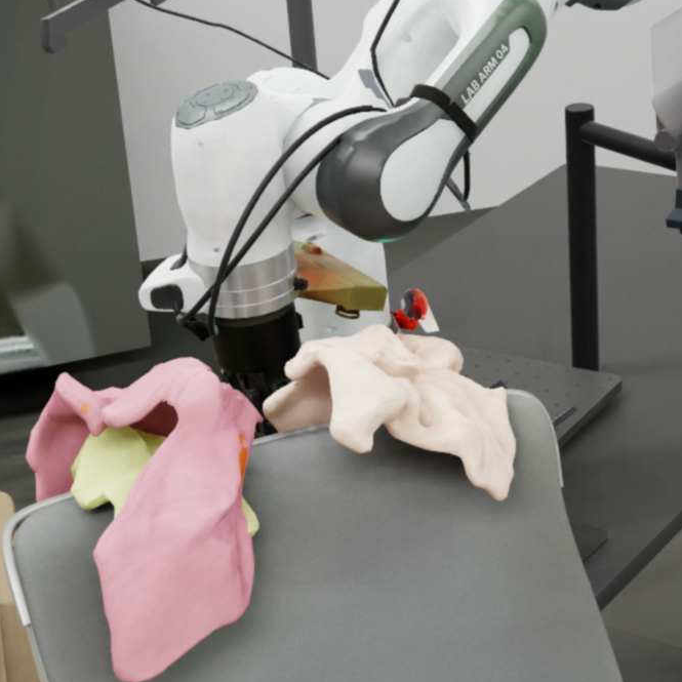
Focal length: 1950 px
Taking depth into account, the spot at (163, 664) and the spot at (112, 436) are nineteen centimetres apart.
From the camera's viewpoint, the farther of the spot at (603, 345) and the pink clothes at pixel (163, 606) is the spot at (603, 345).
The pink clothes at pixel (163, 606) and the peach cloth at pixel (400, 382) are twenty-four centimetres apart.
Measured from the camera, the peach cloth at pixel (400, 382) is one hundred forty-one centimetres away.
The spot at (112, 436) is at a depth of one hundred forty-four centimetres.
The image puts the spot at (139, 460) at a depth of one hundred forty-one centimetres.
